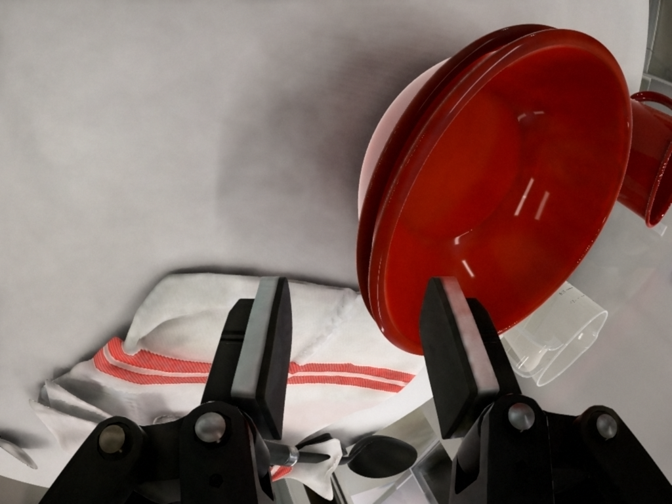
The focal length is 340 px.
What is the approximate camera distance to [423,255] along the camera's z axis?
0.182 meters

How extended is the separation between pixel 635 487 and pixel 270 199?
0.160 meters

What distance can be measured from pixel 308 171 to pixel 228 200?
3.9cm

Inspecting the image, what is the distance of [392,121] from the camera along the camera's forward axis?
107mm

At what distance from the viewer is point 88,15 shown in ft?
0.255

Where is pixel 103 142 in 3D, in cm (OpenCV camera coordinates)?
(-9.3, -4.4, 10.8)

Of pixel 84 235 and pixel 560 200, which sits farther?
pixel 560 200

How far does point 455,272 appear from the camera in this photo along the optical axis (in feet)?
0.623

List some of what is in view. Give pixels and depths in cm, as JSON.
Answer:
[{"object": "small spoon", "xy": [18, 455], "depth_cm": 15.5}, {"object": "large black serving spoon", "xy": [401, 455], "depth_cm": 38.2}, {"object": "red bowl", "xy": [390, 151], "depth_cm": 9.3}]

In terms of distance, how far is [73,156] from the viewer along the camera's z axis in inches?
4.13

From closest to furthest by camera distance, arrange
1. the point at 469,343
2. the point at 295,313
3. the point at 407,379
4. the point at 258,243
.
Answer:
the point at 469,343
the point at 258,243
the point at 295,313
the point at 407,379

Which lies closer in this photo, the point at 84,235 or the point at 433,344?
the point at 433,344

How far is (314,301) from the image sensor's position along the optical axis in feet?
0.623

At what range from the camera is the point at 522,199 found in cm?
18.6

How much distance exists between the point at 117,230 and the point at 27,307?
0.080m

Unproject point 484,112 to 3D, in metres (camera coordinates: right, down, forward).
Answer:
(0.073, -0.069, 0.145)

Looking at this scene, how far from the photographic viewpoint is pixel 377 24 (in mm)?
120

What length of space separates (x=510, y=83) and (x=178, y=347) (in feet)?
0.709
